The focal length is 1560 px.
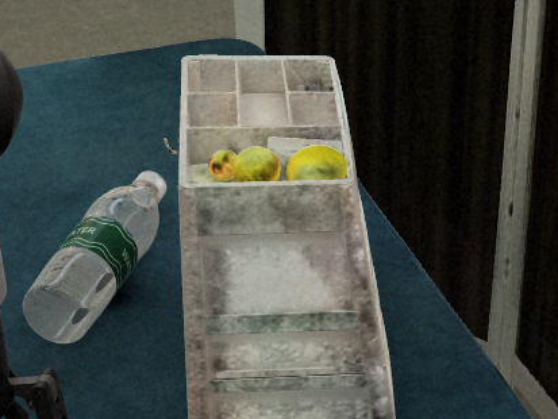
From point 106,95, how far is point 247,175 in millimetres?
650

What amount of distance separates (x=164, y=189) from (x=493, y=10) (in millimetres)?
778

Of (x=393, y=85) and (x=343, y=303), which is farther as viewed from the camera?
(x=393, y=85)

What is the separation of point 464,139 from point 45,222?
0.896 metres

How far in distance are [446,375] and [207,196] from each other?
313 mm

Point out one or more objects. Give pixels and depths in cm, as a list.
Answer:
- yellow lemon (300,162): 110.6 cm
- clear water bottle (100,231): 139.3 cm

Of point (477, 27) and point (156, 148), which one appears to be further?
point (477, 27)

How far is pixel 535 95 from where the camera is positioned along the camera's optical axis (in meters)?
2.140

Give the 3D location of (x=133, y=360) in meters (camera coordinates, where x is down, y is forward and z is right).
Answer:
(0.129, 1.337, -0.125)

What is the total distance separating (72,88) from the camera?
1.765m

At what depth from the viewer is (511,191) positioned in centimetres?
223.5

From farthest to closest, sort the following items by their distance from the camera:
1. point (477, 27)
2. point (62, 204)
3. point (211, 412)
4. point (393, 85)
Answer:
point (393, 85) → point (477, 27) → point (62, 204) → point (211, 412)

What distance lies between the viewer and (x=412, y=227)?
2.416 metres

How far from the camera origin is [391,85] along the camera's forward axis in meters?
2.319

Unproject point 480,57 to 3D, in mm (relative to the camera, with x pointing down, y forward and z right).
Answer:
(-212, 2176, 281)

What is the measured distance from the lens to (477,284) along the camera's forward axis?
237.1 cm

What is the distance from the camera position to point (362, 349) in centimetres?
118.0

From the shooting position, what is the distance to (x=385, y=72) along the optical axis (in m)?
2.316
